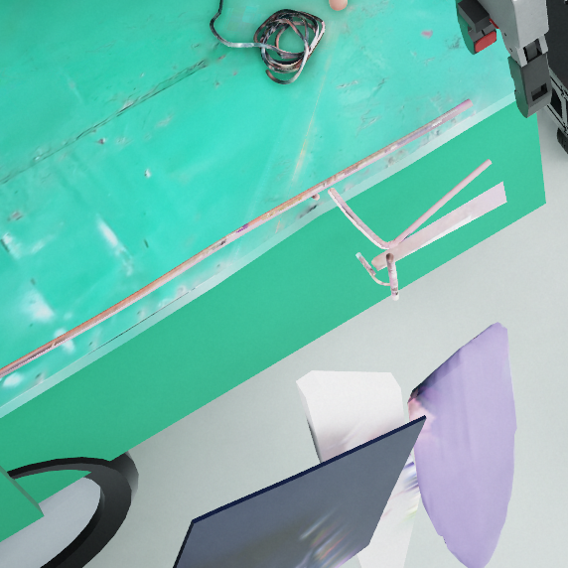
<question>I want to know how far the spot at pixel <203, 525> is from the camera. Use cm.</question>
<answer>201</answer>
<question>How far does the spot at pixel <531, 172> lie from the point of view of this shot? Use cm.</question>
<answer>282</answer>
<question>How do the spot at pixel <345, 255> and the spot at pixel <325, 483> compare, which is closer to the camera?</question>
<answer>spot at pixel <325, 483></answer>
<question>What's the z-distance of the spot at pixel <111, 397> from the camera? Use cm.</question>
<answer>272</answer>
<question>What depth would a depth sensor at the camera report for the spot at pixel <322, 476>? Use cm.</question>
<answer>218</answer>
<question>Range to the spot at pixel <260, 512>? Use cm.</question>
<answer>212</answer>
